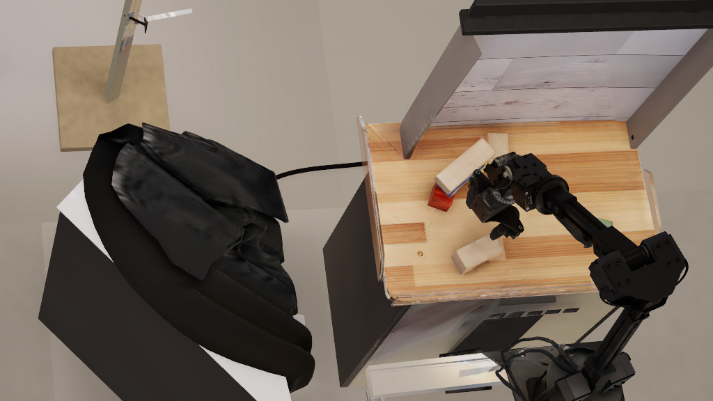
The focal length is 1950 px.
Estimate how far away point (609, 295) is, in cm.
219.3
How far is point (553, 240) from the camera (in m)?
2.693
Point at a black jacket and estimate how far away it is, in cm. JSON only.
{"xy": [158, 236], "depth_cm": 256.0}
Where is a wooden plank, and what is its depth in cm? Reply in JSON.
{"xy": [458, 173], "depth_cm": 261.6}
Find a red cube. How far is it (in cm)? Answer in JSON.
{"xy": [436, 201], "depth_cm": 265.0}
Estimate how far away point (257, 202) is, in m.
2.601
